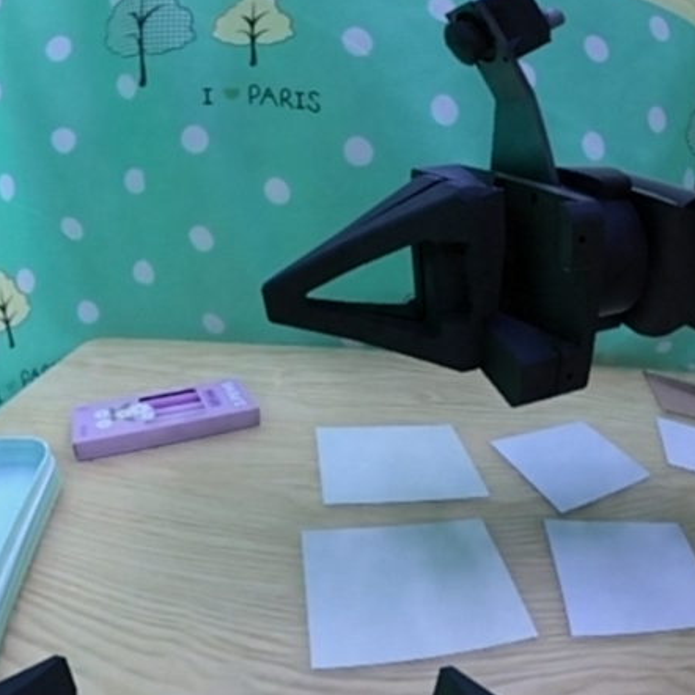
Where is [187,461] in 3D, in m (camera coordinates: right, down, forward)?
(-0.109, 0.079, 0.298)

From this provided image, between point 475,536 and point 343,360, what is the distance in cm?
26.2

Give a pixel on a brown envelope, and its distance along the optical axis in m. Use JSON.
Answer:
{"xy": [664, 392], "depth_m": 0.445}

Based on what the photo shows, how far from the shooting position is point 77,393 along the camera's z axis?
37.3cm

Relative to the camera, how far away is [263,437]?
334mm

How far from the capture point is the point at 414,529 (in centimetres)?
25.2

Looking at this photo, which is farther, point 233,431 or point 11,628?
point 233,431

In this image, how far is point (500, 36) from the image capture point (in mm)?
124

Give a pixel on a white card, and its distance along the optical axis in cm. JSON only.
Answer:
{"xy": [566, 481], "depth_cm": 29.7}

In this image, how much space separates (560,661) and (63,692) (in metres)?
0.20

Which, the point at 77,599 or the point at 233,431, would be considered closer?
the point at 77,599

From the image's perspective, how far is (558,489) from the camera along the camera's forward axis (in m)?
0.29

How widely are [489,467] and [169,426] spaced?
23.2 centimetres

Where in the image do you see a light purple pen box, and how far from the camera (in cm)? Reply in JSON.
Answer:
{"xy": [231, 408], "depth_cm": 33.8}

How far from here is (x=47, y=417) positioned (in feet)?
1.08

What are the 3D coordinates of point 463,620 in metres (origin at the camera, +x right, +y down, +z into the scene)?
(0.059, 0.129, 0.191)

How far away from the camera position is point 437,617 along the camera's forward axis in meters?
0.19

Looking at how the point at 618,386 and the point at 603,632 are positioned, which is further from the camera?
the point at 618,386

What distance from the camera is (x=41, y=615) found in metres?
0.16

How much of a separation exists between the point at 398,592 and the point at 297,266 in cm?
16.3
